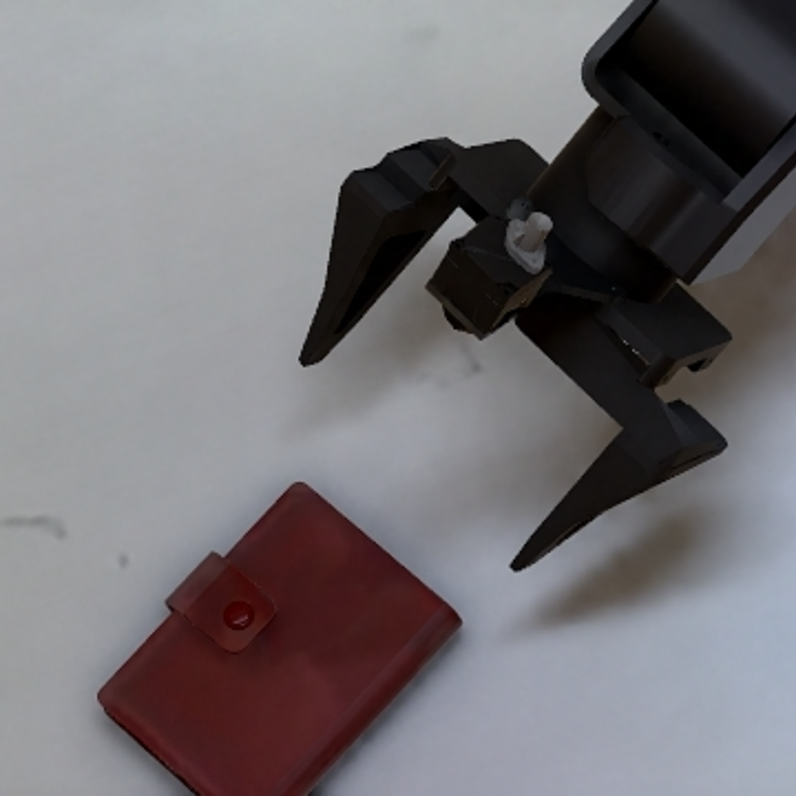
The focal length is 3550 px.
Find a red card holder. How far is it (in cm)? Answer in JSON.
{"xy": [279, 653], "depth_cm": 124.8}
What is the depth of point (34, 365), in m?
1.311
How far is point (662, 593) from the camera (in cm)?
125.7
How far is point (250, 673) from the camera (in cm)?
124.7
